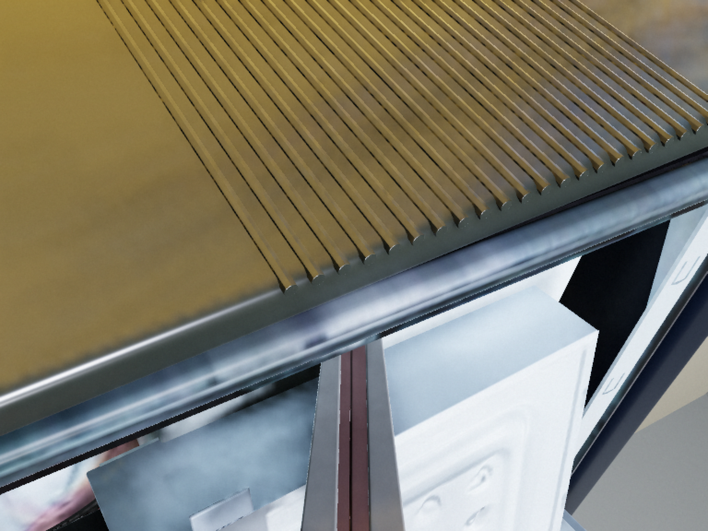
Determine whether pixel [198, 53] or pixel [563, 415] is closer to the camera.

pixel [198, 53]

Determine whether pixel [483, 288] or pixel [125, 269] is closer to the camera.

pixel [125, 269]

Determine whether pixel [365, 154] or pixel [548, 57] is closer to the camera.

pixel [365, 154]

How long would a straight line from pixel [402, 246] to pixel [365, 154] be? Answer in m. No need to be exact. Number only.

0.02

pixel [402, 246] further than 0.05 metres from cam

Yes.

